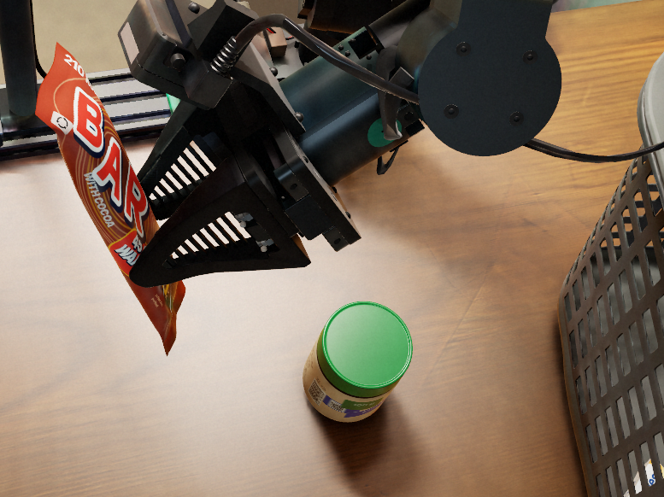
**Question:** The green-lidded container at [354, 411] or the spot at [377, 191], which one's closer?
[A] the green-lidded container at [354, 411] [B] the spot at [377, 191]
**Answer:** [A]

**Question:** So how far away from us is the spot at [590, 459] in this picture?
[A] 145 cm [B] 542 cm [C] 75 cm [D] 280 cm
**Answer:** [C]

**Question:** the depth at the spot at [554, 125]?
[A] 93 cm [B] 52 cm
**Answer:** [A]

